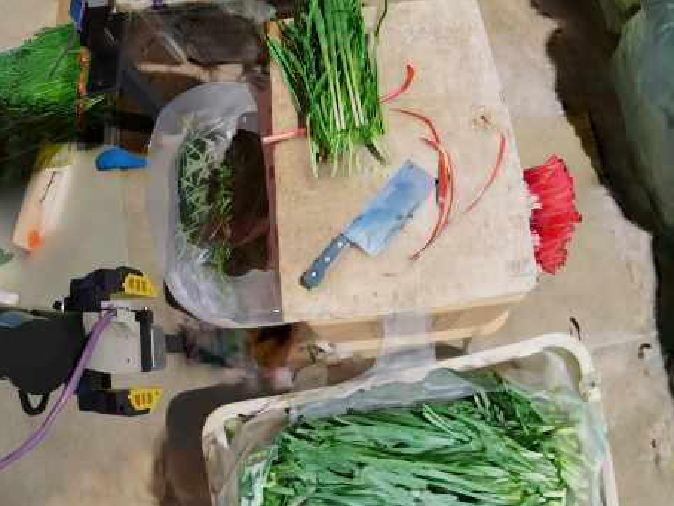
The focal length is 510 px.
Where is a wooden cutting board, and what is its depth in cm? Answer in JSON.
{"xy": [471, 258], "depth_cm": 79.7}
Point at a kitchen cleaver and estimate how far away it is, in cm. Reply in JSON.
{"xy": [410, 199], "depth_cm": 83.7}
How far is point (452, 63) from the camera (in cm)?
90.2
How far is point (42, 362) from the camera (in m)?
0.32
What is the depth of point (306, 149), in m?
0.89
